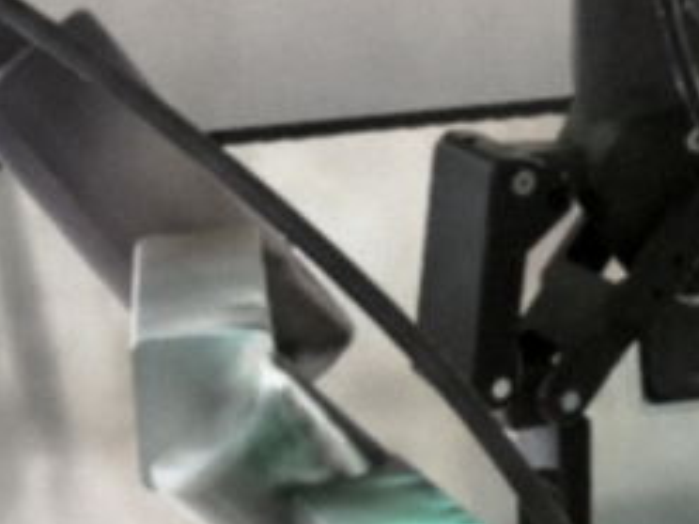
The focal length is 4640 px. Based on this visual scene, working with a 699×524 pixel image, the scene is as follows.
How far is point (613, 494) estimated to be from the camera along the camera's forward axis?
1.53m

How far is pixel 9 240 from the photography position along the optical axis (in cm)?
146.1

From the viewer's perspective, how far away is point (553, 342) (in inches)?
41.66

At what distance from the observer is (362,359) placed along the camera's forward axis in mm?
1499

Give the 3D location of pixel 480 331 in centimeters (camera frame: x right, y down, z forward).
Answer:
(2.9, 1.5, 102.0)

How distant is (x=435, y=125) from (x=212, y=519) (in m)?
0.80

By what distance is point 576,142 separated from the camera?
3.397 feet

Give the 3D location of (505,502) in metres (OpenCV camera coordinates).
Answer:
(0.051, 0.079, 1.515)

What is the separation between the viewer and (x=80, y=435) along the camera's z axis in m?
1.47

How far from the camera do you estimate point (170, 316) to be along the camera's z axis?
73.1cm

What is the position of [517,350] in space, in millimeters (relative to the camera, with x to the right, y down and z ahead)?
(37, 20, 1027)

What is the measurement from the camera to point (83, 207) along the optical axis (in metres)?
0.81

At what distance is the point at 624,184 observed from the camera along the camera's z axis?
1.03 m

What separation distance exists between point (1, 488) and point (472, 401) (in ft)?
2.42
